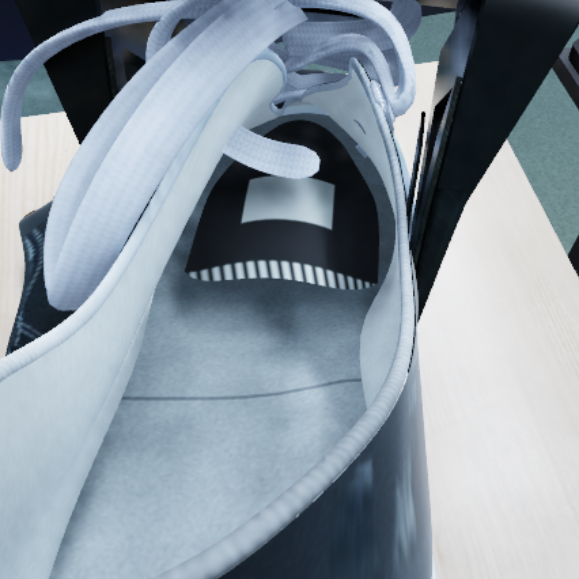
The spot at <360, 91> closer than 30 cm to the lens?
Yes.
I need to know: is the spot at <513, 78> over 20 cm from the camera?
No.
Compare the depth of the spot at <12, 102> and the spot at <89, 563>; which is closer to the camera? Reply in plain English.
Comparing how far the spot at <12, 102> and the spot at <89, 563> are from the camera, the nearer is the spot at <89, 563>.
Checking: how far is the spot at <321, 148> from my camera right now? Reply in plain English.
The picture puts the spot at <321, 148> at a depth of 16.3 cm.
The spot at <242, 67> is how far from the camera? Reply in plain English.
Seen from the camera, the spot at <242, 67> lies at a depth of 10.0 cm.
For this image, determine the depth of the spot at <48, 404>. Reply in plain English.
The camera is separated from the spot at <48, 404> by 7.7 cm.
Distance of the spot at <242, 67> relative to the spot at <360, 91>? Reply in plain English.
Between the spot at <360, 91> and the spot at <242, 67>, the distance is 4.3 cm.
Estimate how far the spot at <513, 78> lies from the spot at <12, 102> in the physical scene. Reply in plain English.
The vector from the spot at <12, 102> to the spot at <513, 78> has a length of 10.6 cm.
